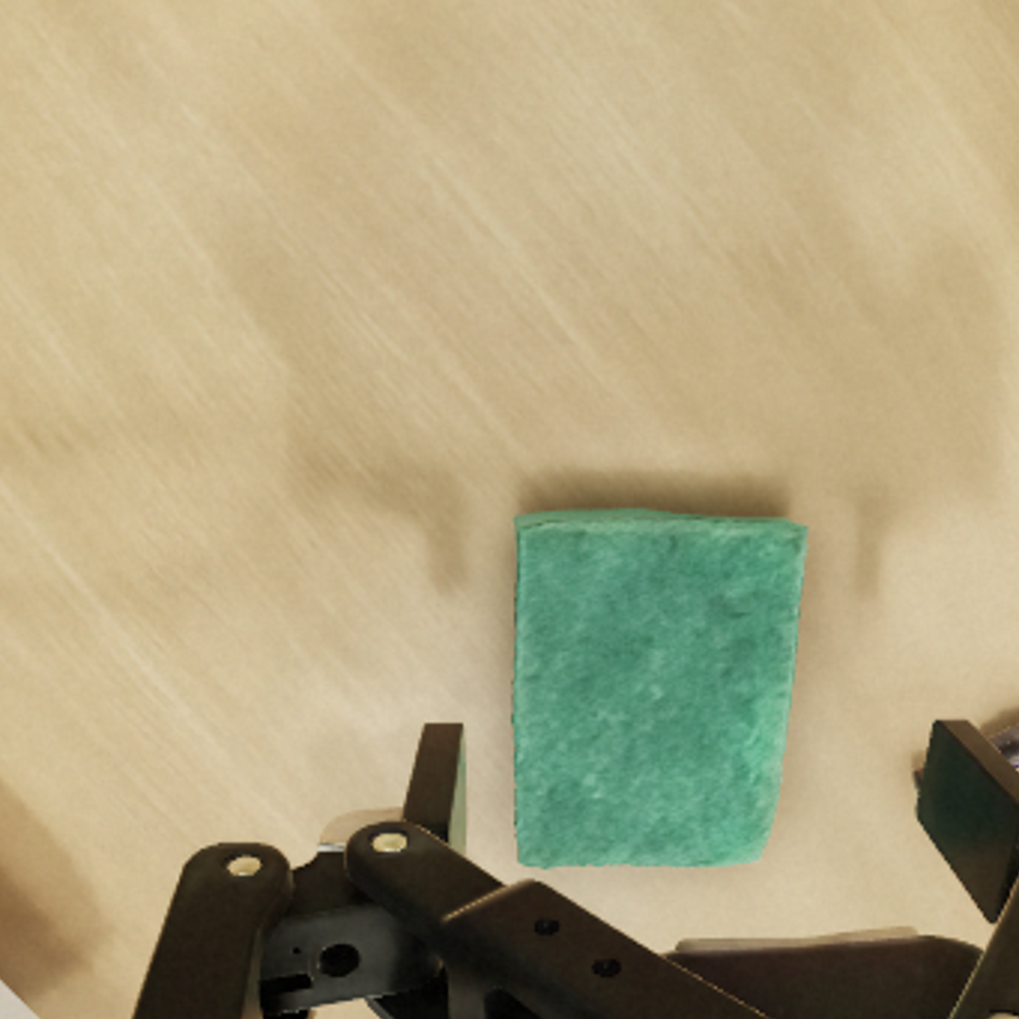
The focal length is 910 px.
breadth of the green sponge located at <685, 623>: 6.1 centimetres
